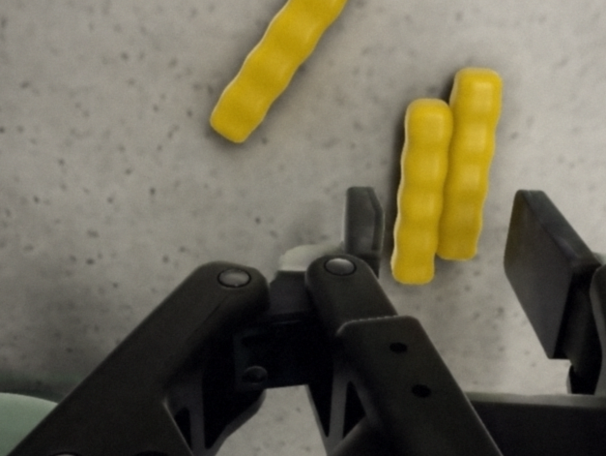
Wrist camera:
Q: Which has the lower depth value, point <424, 400> or point <383, 129>? Tell me briefly.
A: Point <424, 400> is closer.
Q: From the camera, how far is point <404, 241>? Answer in millimetres. Tell me briefly.
A: Somewhere near 198 mm.
Q: Measure how far point <467, 371> and point <404, 241> are from each other. Answer in millimetres. Tell me briefly.
A: Roughly 61 mm.
Q: What distance is point <389, 176> from the camera at? Answer in millimetres. Tell me briefly.
A: Looks like 201 mm.
Q: Which would the camera see as farther away: point <282, 407> or point <535, 142>? Tell me briefly.
A: Probably point <282, 407>.
